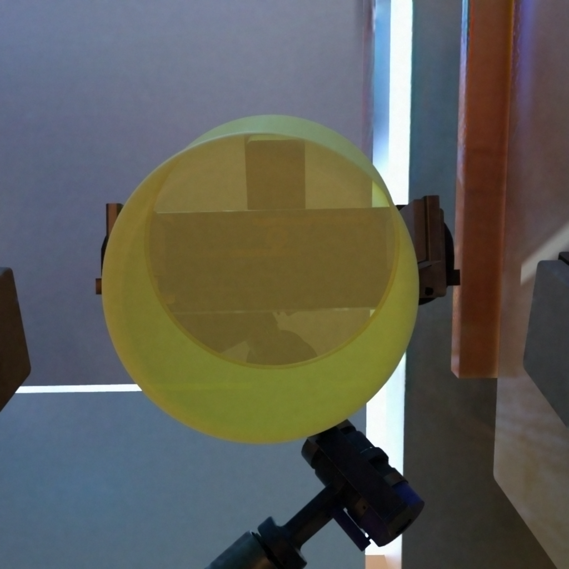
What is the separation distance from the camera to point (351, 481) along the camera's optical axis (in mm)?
679

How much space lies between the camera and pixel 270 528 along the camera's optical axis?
2.278 ft

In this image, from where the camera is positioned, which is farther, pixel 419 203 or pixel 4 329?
pixel 419 203

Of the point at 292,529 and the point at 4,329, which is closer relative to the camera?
the point at 4,329

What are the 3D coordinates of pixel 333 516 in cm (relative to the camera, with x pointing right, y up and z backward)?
(5.8, -27.2, -71.3)

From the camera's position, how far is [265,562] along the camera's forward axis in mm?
672

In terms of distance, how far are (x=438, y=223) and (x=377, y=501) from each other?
55.3 centimetres

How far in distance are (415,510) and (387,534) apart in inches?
1.72

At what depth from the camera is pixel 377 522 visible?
0.672 meters

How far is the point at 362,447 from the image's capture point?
28.43 inches

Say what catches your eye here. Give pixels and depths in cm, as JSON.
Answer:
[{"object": "yellow plastic cup", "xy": [236, 268], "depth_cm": 10.6}]

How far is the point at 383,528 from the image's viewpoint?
0.666 meters

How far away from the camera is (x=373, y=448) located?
72.1 cm

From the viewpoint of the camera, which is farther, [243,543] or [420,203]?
[243,543]

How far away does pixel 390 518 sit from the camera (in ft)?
2.122

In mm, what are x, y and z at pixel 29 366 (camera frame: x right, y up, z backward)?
(-39, -12, -92)

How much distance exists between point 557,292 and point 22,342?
76mm

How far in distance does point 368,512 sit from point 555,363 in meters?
0.650
